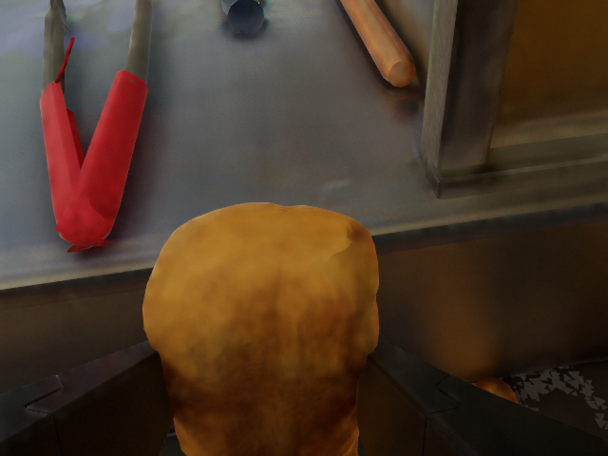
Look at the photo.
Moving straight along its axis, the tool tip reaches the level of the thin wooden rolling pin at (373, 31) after 10 inches.
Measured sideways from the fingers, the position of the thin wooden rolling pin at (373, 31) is 2 inches to the right.
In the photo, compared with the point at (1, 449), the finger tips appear higher.
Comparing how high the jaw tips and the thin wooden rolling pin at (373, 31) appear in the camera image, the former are lower.
